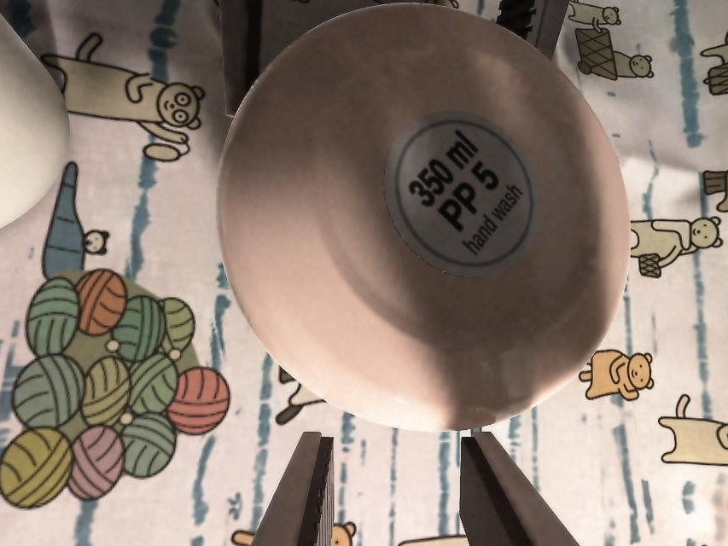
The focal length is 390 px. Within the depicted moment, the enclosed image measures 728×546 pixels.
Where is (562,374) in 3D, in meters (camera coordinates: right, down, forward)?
(0.034, 0.018, 0.068)

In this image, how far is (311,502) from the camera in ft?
0.229

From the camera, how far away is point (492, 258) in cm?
6.7

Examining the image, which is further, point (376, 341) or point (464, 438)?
point (464, 438)

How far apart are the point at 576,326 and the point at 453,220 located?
0.029 metres

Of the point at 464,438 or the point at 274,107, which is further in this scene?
the point at 464,438

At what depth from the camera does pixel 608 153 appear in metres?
0.079

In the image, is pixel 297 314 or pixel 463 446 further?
pixel 463 446

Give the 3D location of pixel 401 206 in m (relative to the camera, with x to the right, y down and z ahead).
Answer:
(0.006, -0.011, 0.064)

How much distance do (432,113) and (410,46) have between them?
12mm

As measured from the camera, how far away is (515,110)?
0.074m

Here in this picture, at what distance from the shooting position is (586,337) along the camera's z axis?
0.231 feet

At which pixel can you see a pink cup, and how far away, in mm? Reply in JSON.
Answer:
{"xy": [432, 289], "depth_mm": 64}

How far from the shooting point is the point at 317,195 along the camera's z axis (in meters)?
0.060

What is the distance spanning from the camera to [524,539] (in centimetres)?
6.1

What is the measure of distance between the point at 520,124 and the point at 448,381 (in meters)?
0.049

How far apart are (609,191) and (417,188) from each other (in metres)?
0.040

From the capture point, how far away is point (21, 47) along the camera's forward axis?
4.53 inches
